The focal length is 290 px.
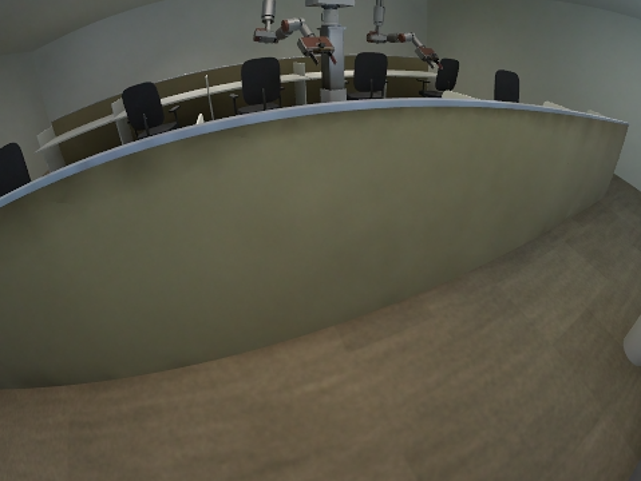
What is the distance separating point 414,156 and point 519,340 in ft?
3.652

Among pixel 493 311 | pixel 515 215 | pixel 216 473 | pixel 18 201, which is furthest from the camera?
pixel 515 215

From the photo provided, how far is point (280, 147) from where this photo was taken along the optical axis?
75.7 cm

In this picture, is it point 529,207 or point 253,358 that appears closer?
point 253,358

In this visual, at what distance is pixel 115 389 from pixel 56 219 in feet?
3.098

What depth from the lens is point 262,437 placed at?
3.077 ft

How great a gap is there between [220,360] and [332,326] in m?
0.572

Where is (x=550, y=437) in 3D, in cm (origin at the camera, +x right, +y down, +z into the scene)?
(101.2, 87.6, 75.3)

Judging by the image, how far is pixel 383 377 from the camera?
1.138 metres

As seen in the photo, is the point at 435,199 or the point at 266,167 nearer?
the point at 266,167

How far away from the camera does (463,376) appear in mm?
1092

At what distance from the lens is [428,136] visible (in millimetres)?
911

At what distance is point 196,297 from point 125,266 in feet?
0.930

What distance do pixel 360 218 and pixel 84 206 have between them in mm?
908

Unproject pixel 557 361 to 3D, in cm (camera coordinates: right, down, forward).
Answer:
(123.0, 63.8, 103.6)

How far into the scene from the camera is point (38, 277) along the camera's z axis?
2.123ft

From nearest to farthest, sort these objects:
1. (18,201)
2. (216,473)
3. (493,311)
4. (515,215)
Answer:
1. (18,201)
2. (216,473)
3. (493,311)
4. (515,215)

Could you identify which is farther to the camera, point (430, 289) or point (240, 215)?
point (430, 289)

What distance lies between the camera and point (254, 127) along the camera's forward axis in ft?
2.288

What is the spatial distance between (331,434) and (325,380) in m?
0.254

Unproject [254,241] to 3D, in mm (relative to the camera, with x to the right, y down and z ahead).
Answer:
(-212, 3, 912)

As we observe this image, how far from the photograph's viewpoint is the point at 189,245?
82.9 centimetres

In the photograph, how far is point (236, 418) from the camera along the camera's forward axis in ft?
3.271
